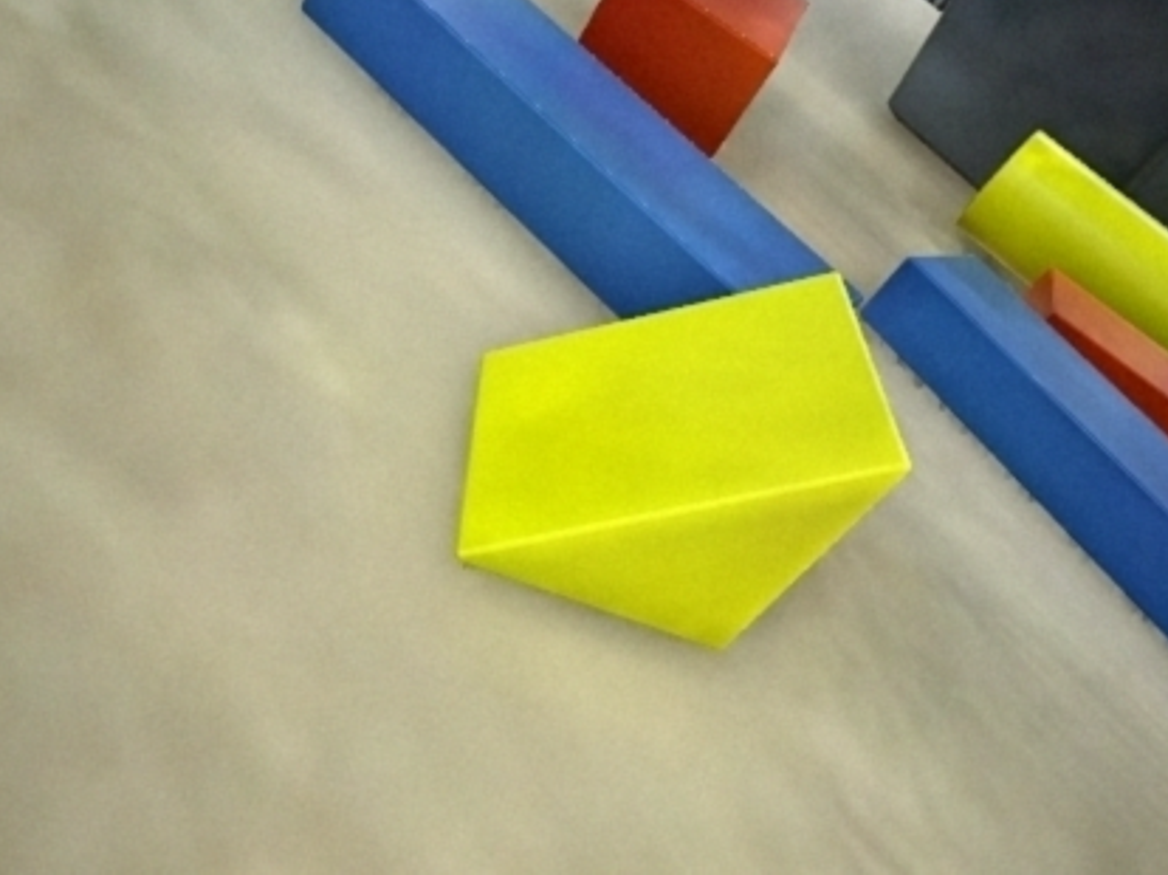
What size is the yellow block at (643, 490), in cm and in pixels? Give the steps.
True span ~ 4.0 cm
Endpoints: (457, 534), (899, 431)
Apparent span = sqrt((899 - 457)**2 + (534 - 431)**2) = 454 px
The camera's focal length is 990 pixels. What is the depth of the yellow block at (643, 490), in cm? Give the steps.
Distance = focal length * true span / apparent span = 990 * 4.0 / 454 = 8.7 cm
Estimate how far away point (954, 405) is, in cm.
16.7
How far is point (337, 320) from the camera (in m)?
0.105
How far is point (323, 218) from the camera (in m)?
0.116
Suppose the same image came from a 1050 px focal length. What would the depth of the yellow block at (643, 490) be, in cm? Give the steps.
Distance = focal length * true span / apparent span = 1050 * 4.0 / 454 = 9.3 cm
